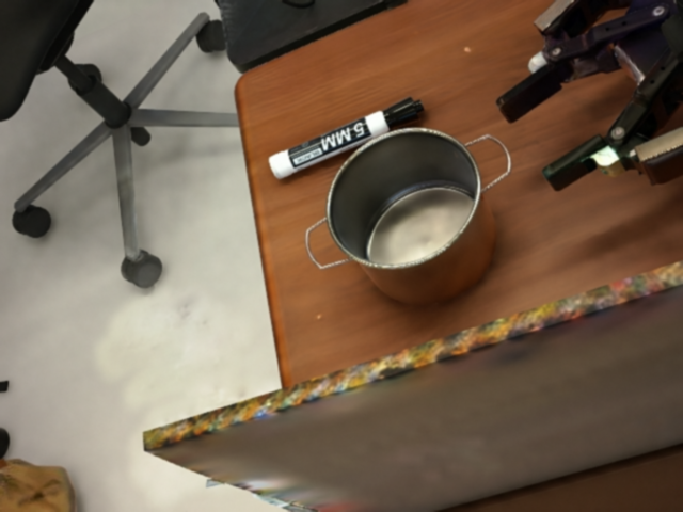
1. width check, the silver metal pot vs 200 mm: is it wider
(Y/N)
N
2. Which is further into the scene, the silver metal pot or the cardboard backdrop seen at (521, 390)?
silver metal pot
